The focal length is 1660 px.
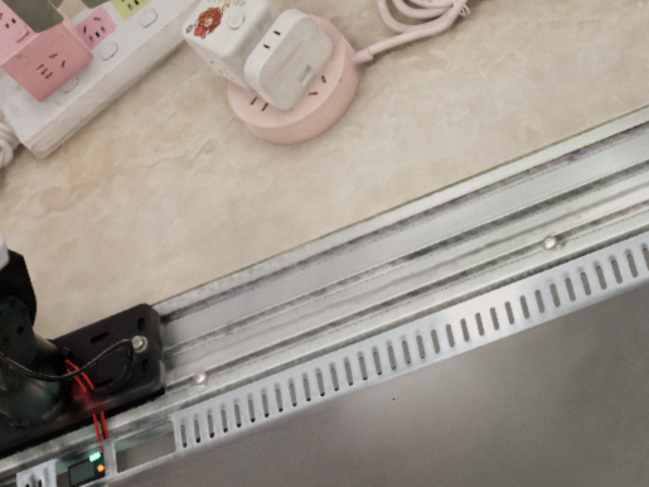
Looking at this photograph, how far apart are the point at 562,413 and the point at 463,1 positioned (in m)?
0.337

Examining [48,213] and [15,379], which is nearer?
[15,379]

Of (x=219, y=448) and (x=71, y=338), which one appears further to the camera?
(x=71, y=338)

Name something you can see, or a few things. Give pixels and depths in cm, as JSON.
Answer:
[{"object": "white plug adapter", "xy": [289, 77], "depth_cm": 122.3}]

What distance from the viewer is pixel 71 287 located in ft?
4.264

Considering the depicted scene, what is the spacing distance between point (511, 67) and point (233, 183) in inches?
9.10

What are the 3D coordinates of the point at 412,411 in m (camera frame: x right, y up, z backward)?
(0.059, -0.113, -1.111)

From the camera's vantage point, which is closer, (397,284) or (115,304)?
(397,284)

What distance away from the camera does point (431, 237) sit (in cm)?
117.2

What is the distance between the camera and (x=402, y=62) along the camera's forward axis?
4.121 ft

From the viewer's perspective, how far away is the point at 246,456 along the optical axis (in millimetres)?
1152

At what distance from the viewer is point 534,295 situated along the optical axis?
1.113 metres

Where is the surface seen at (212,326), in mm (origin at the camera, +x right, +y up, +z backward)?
(-83, -61, -1221)

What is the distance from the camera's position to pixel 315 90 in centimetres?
124.1

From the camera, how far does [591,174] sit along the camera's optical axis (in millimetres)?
1138

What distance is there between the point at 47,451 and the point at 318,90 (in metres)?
0.336

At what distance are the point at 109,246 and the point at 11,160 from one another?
148 mm

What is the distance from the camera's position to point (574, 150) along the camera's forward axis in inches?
45.48
